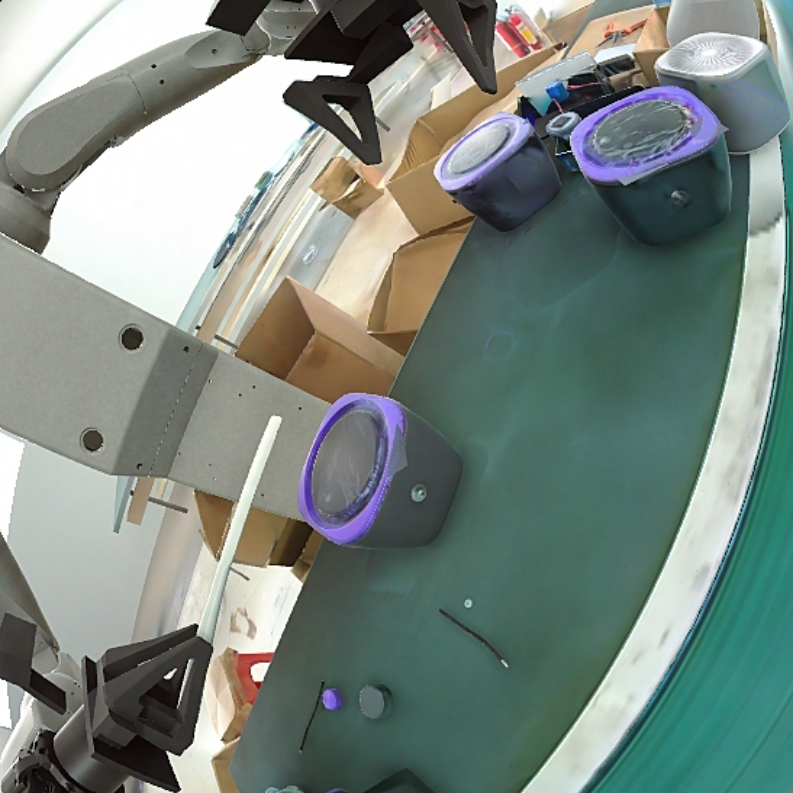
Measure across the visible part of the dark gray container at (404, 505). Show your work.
Physical size ≈ 12.0 cm
Edges: (389, 549), (432, 426)
Apparent size = √((432 − 389)² + (549 − 426)²) = 130 px
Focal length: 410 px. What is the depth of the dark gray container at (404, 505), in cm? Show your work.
Distance from the camera = focal length × physical size ÷ apparent size = 410 × 12.0 ÷ 130 = 37.8 cm
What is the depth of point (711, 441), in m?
0.26
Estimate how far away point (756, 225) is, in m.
0.27
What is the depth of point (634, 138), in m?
0.27
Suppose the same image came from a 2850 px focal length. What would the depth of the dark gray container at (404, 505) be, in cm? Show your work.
Distance from the camera = focal length × physical size ÷ apparent size = 2850 × 12.0 ÷ 130 = 263.1 cm
